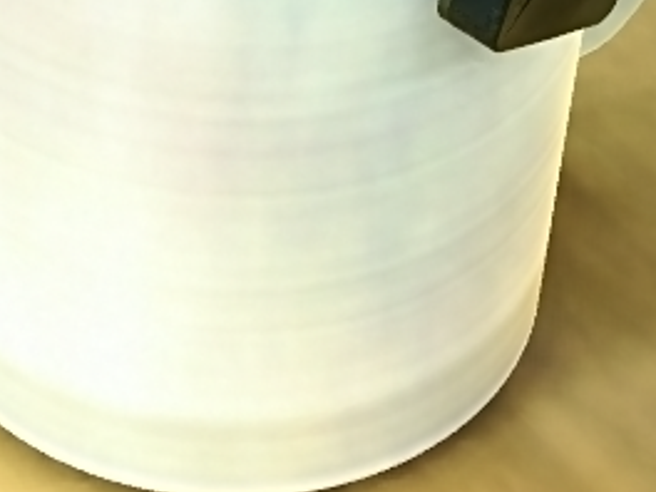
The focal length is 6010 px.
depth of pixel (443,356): 58.1 cm
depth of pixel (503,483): 59.0 cm
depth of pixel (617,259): 61.3 cm
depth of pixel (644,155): 62.4 cm
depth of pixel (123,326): 56.9 cm
